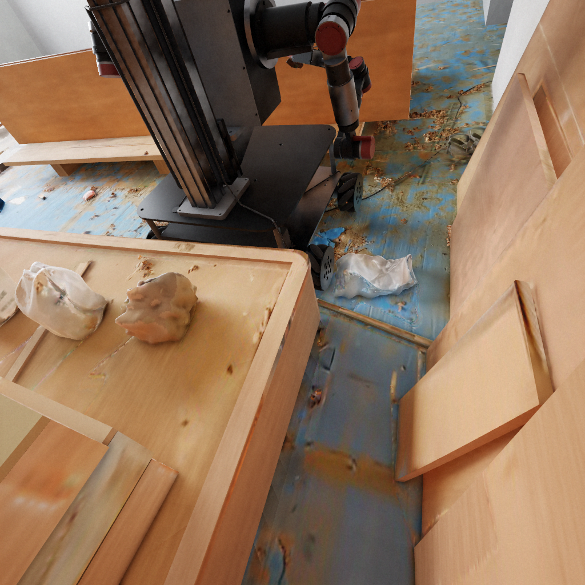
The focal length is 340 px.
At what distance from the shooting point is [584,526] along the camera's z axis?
11.28 inches

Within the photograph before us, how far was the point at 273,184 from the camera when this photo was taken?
1046mm

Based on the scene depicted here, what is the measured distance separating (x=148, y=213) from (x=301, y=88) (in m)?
0.893

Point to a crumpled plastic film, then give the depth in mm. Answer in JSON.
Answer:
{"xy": [382, 272], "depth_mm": 1098}

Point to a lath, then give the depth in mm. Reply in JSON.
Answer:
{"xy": [426, 343], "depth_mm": 928}

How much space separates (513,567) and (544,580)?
0.172ft

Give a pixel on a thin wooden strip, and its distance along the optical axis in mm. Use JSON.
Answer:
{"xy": [39, 333], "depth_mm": 903}

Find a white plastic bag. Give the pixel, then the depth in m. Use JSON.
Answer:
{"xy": [48, 289], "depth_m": 0.782}

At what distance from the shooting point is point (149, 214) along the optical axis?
1078 mm

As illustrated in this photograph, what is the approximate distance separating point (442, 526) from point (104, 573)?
526mm

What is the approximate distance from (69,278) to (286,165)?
708 mm

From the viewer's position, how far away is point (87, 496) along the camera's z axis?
0.435 metres

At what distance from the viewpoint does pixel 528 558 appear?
0.347m

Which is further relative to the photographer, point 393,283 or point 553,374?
point 393,283

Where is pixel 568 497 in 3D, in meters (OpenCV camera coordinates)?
(0.252, 0.187, 0.307)

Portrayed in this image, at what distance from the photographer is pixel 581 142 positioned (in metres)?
0.582

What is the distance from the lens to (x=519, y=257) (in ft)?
1.790

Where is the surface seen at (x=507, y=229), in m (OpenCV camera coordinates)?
(0.435, -0.128, 0.681)

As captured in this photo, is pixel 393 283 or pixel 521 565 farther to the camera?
pixel 393 283

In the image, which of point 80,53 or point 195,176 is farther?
point 80,53

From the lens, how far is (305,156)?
1116 mm

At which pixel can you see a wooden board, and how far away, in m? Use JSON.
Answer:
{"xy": [502, 387], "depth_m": 0.456}
